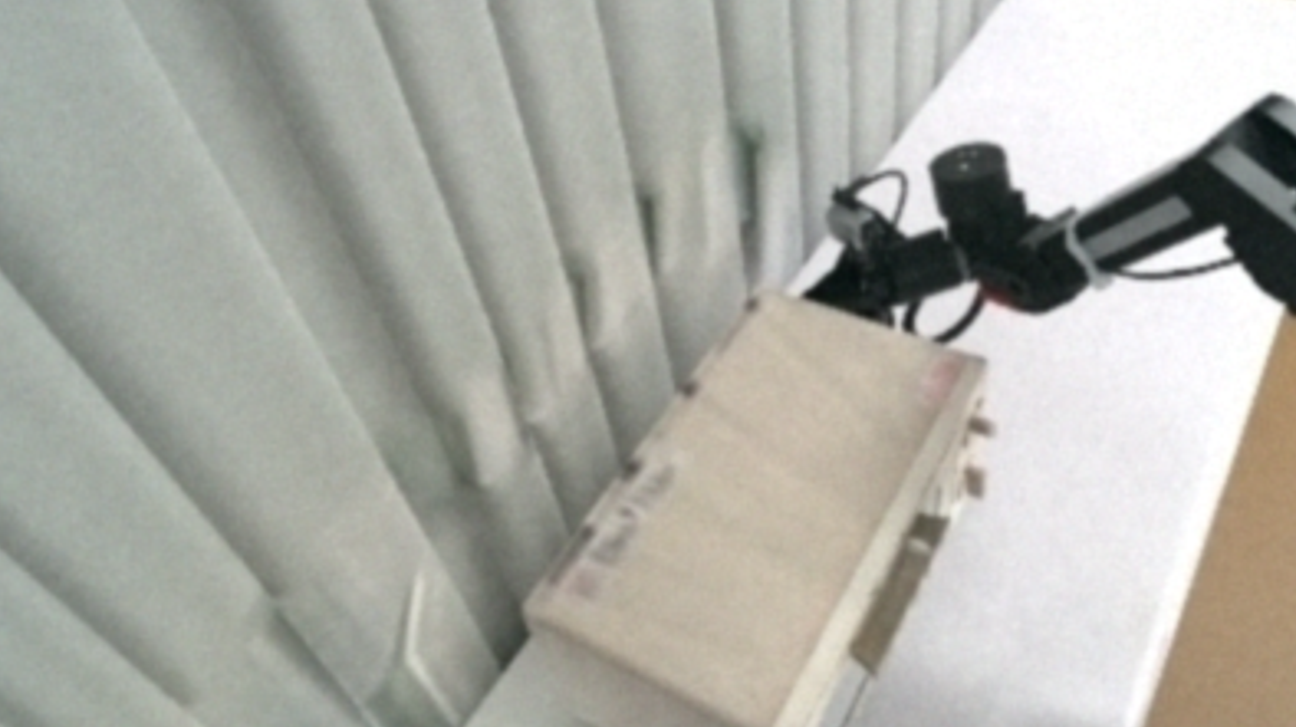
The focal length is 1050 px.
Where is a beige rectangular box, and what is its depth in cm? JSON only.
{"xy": [768, 442], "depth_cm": 80.3}
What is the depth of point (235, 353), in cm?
56.3
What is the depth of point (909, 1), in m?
1.257
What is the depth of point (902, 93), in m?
1.348
